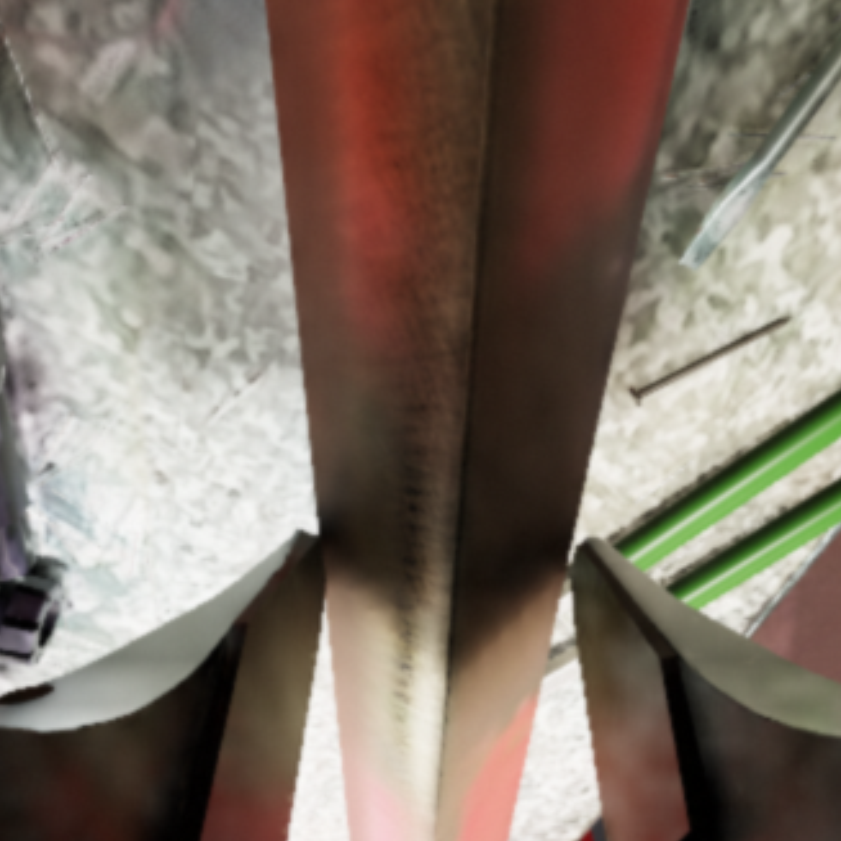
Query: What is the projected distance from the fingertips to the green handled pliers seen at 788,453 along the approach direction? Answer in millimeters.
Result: 48 millimeters.
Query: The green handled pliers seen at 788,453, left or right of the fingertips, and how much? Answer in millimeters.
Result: Right 92 millimeters.
